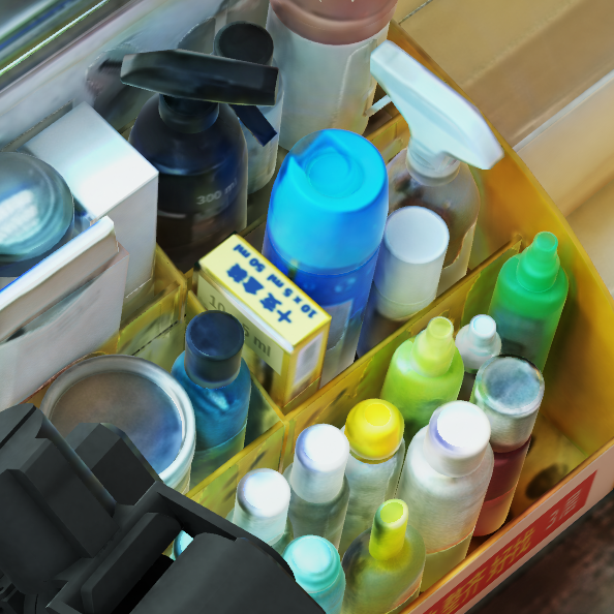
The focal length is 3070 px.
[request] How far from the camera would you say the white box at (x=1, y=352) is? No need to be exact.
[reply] Looks like 161 centimeters.
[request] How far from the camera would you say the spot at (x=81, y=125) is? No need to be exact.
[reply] Looks like 167 centimeters.
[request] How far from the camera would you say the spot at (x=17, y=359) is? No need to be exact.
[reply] Looks like 164 centimeters.
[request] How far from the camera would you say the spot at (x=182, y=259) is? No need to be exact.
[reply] Looks like 175 centimeters.
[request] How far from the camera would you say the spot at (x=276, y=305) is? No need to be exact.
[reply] Looks like 170 centimeters.
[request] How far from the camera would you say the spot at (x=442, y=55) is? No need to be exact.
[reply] Looks like 195 centimeters.
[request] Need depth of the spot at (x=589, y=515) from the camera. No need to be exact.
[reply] That's 190 centimeters.
